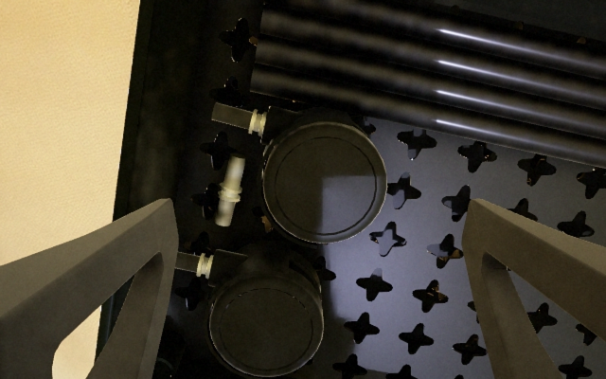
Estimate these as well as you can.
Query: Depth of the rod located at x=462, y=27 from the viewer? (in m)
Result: 0.181 meters
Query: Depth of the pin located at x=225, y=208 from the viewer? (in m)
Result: 0.203 meters
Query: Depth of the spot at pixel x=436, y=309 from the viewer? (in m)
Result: 0.225 meters
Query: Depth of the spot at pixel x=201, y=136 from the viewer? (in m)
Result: 0.202 meters
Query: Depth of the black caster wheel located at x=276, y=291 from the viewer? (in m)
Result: 0.186 meters
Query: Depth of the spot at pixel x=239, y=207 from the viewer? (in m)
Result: 0.211 meters
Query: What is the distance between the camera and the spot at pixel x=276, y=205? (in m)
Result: 0.176 meters
